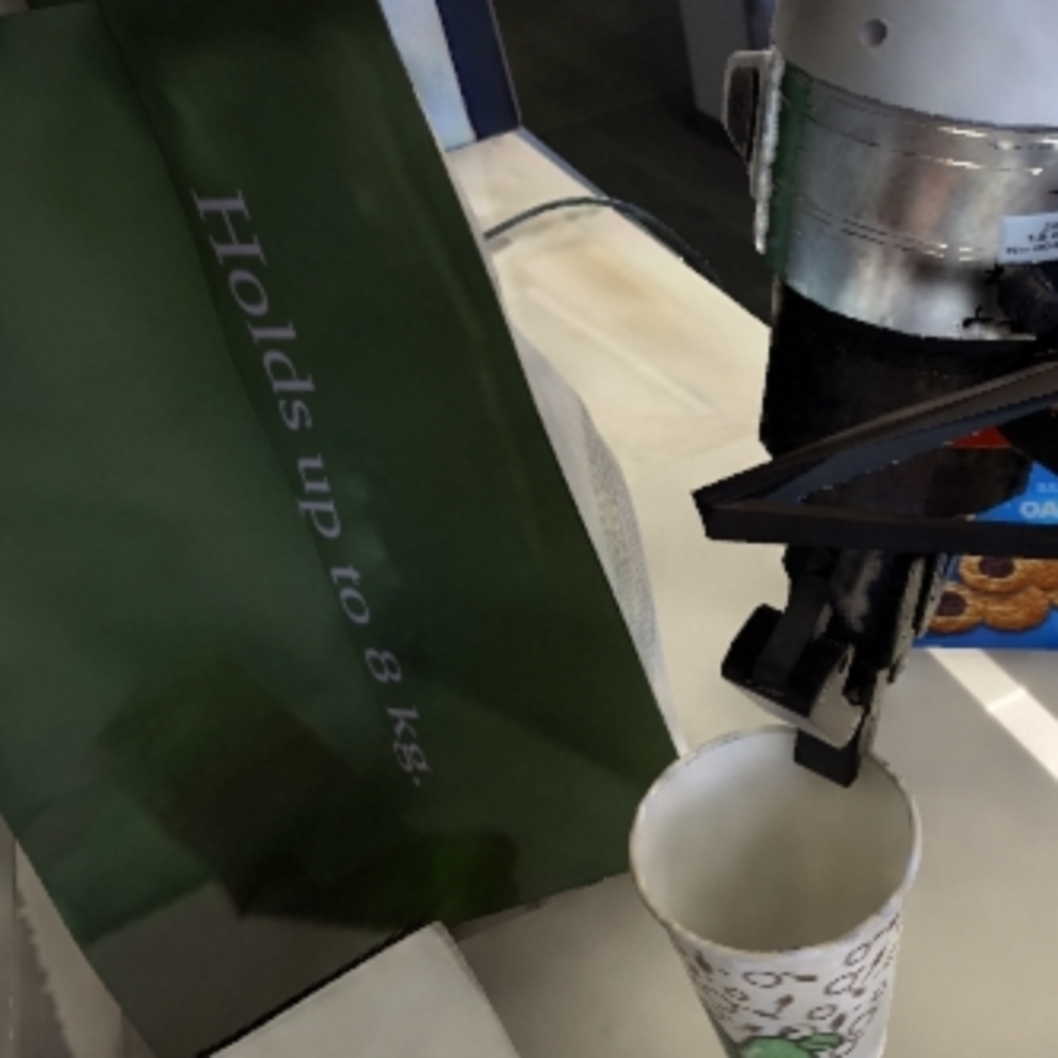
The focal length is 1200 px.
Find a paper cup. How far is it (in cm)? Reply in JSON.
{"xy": [722, 843], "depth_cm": 41.8}
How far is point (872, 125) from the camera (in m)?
0.23
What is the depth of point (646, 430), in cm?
95.8
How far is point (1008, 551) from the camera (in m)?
0.22
